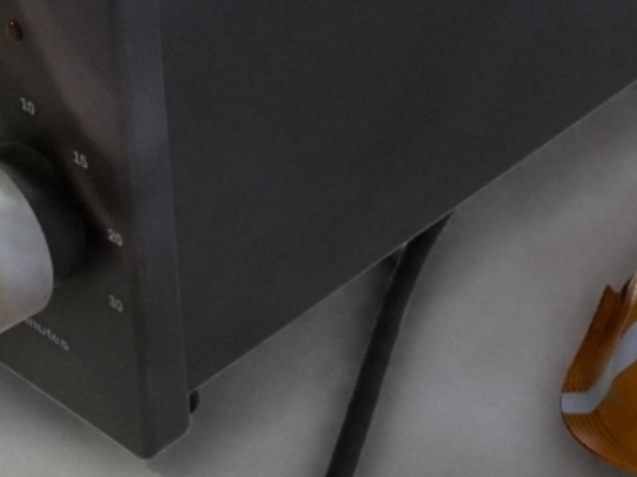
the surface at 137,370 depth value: 23.1 inches.
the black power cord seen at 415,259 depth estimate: 25.8 inches.
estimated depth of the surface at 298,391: 24.9 inches.
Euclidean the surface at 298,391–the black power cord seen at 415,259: 1.8 inches.
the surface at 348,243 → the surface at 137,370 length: 2.4 inches.
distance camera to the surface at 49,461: 24.6 inches.
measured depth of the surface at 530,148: 25.5 inches.
